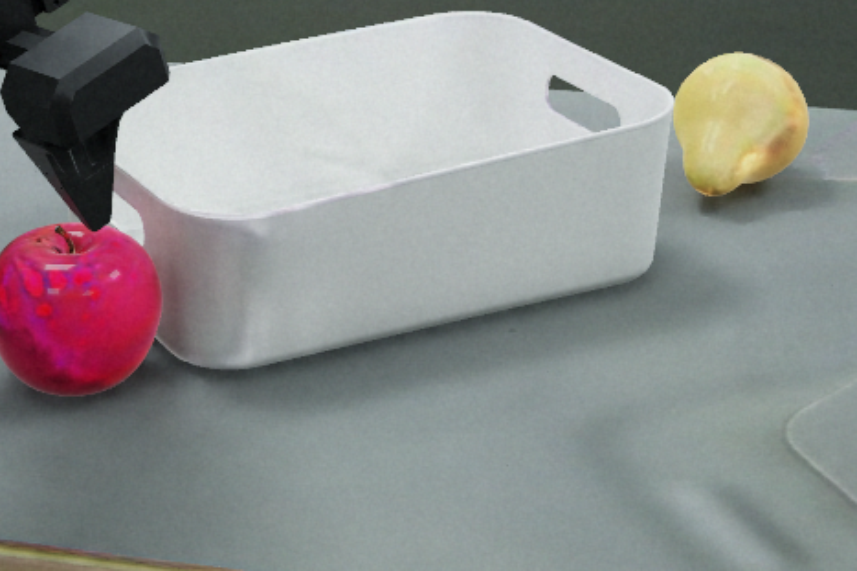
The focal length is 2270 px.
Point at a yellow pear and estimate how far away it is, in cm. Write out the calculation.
Pixel: (725, 118)
Edges: (679, 139), (803, 97)
Apparent size = √((803 - 679)² + (139 - 97)²) = 131 px
Actual size ≈ 7.2 cm
Distance = focal length · actual size / apparent size = 2270 · 7.2 / 131 = 124.8 cm
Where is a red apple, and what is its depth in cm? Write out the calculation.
Pixel: (76, 289)
Edges: (74, 222), (74, 396)
Apparent size = 396 - 222 = 174 px
Actual size ≈ 8.2 cm
Distance = focal length · actual size / apparent size = 2270 · 8.2 / 174 = 107.0 cm
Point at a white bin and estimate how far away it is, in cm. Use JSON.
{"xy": [386, 191], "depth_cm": 106.7}
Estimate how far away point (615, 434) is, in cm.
102.0
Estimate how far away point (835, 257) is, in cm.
120.1
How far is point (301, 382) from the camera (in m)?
1.071
